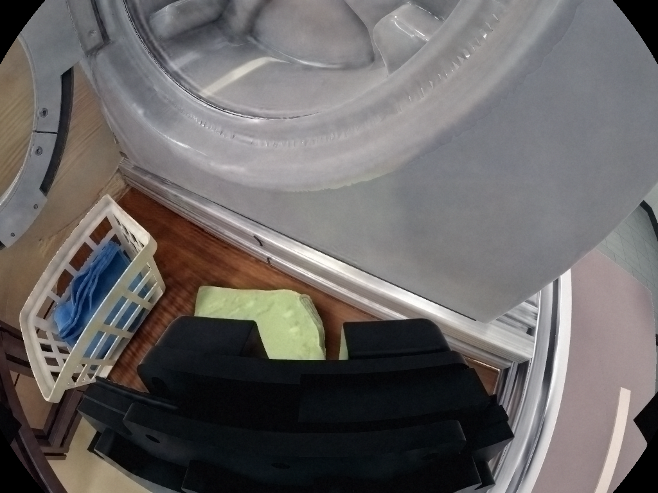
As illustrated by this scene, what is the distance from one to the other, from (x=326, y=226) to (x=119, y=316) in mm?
160

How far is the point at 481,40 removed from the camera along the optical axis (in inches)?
2.08

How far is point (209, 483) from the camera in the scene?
24 mm

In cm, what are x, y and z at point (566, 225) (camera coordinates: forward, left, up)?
(6.0, -7.9, 0.7)

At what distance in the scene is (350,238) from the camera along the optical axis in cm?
13.3

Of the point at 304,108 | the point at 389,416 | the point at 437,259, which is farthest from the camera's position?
the point at 304,108

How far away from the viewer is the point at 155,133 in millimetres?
148

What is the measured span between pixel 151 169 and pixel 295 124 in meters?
0.174

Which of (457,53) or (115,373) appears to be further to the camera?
(115,373)

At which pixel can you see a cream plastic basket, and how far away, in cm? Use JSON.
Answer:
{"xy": [101, 208], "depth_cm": 16.7}

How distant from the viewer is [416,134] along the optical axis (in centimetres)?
7.2

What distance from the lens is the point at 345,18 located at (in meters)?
0.136

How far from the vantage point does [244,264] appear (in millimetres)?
201

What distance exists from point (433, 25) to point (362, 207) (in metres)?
0.105

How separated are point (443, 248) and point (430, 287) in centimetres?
3.6

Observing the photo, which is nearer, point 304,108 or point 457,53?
point 457,53

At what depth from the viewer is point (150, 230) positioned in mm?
223

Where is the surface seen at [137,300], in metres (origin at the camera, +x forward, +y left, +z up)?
(0.153, 0.142, -0.040)
